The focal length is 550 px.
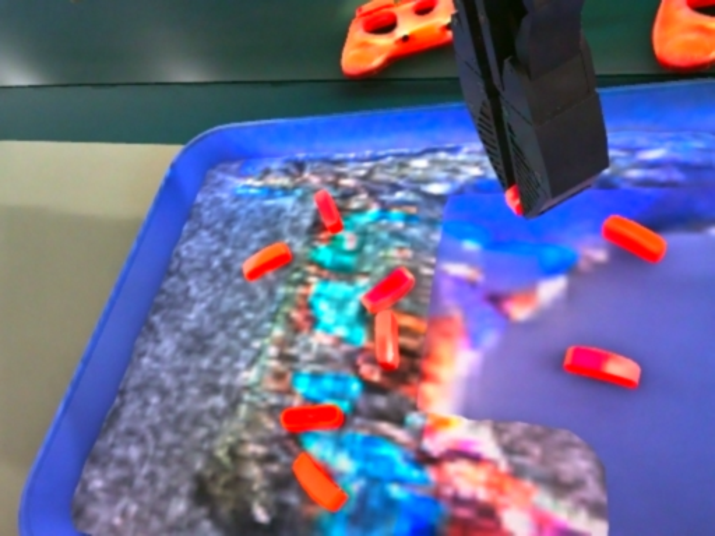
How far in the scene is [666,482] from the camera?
0.806 ft

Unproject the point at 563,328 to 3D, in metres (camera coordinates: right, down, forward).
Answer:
(0.111, 0.033, 0.296)

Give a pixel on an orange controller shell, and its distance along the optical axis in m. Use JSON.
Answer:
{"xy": [355, 56], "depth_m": 0.434}

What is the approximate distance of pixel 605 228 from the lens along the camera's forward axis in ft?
0.98

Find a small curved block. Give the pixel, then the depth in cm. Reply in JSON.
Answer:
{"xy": [598, 360], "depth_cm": 26.4}

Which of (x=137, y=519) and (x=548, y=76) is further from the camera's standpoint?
(x=137, y=519)

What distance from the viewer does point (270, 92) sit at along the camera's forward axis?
489 mm

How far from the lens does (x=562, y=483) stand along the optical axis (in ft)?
0.83

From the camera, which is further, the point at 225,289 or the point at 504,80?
the point at 225,289

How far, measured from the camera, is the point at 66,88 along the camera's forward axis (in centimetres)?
61.0

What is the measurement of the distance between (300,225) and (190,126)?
190 millimetres

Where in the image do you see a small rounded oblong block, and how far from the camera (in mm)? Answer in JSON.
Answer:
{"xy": [391, 327], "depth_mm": 306}

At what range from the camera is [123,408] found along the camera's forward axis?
1.150 ft

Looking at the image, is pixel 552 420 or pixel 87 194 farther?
pixel 87 194

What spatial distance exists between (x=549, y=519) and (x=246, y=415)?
170mm

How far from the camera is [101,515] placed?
31.8 centimetres

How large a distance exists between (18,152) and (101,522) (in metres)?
0.42

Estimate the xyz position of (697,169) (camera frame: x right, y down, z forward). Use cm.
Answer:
(19.3, -5.6, 31.3)

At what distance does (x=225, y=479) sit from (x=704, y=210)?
0.30m

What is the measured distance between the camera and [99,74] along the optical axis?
1.952ft
